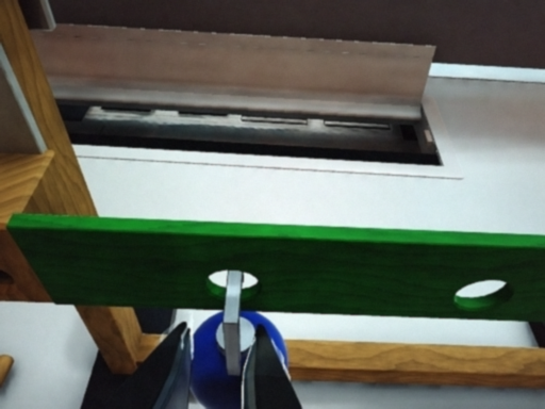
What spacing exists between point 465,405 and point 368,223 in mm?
126

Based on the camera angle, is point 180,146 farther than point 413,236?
Yes

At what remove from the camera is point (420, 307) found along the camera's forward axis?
0.11 metres

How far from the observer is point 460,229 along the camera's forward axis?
30.3 cm

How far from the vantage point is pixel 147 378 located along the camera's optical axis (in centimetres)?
8.4

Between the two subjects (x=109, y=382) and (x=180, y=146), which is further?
(x=180, y=146)

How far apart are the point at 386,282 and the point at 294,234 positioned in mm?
28

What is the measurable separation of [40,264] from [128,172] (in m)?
0.24

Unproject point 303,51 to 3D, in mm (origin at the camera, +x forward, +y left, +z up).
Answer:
(385, -28, 137)

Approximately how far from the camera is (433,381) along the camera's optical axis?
0.703 feet

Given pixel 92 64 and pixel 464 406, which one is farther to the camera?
pixel 92 64

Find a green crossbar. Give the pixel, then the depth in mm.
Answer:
[378, 281], 102 mm

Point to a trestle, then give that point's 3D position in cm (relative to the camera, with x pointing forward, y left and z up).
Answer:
[359,363], at (20.7, -4.2, -7.7)

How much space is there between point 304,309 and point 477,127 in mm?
343

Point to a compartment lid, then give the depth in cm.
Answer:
(143, 81), 40.7 cm

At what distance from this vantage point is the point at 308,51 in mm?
385

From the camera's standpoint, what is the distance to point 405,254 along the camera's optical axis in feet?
0.31

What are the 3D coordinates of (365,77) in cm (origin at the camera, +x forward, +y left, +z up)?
(39.7, -8.6, 11.8)

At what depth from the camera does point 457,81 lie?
0.44 meters

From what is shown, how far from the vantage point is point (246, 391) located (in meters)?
0.08
